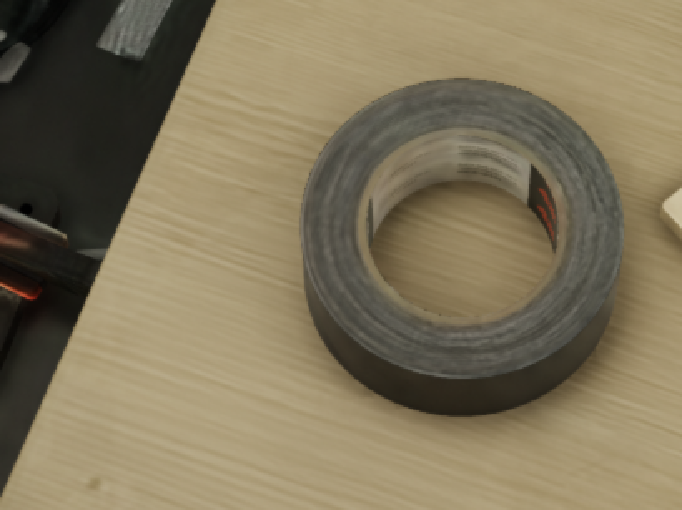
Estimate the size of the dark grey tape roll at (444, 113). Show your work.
Actual size ~ 13.5 cm
Edge pixels: (461, 78), (461, 416)
Apparent size = 416 - 78 = 338 px
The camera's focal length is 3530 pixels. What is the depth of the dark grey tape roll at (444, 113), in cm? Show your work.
Distance = focal length * actual size / apparent size = 3530 * 13.5 / 338 = 141.0 cm
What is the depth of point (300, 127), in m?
1.450
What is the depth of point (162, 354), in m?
1.412
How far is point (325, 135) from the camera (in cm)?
144.9
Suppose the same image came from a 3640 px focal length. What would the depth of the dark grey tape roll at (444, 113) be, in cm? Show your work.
Distance = focal length * actual size / apparent size = 3640 * 13.5 / 338 = 145.4 cm
